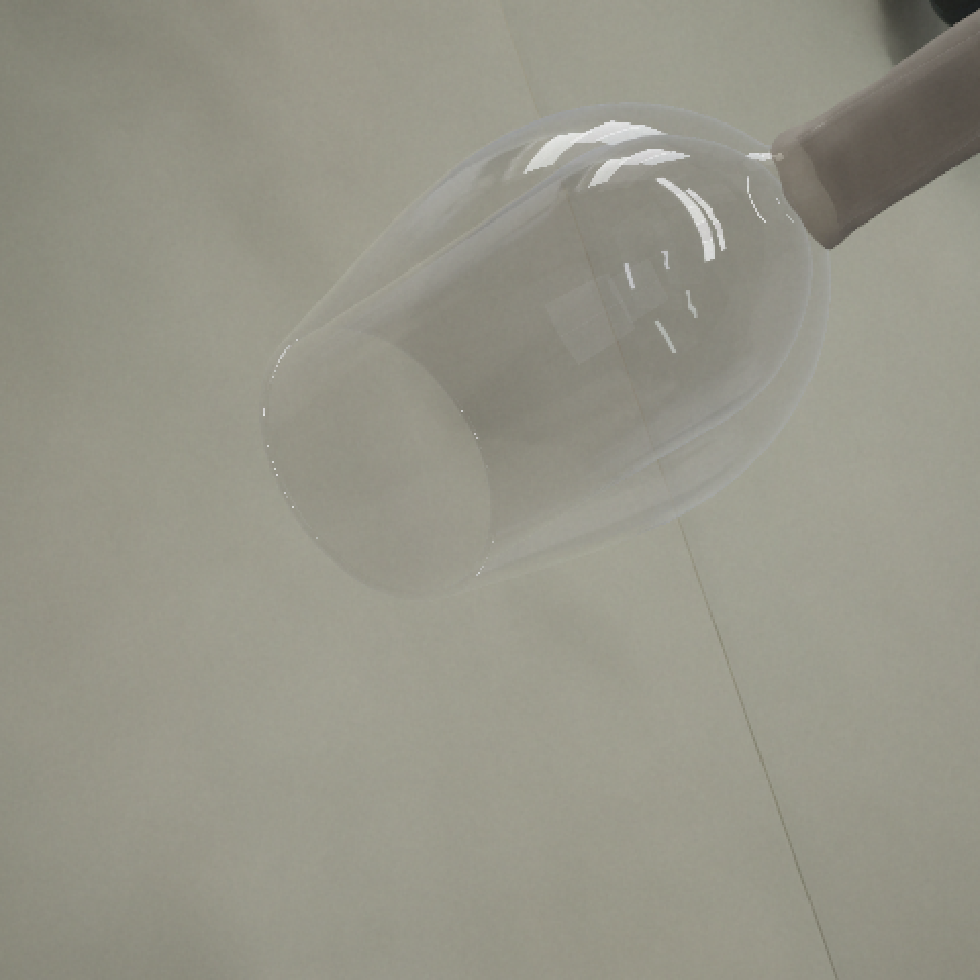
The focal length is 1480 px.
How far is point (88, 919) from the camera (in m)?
0.199
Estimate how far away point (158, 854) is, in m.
0.211
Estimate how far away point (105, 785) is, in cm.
20.9
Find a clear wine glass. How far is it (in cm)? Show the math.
Pixel: (586, 321)
Edge pixels: (577, 108), (820, 351)
Apparent span = √((820 − 577)² + (351 − 108)²) = 344 px
Real span ≈ 5.2 cm
Depth = focal length × real span / apparent span = 1480 × 5.2 / 344 = 22.4 cm
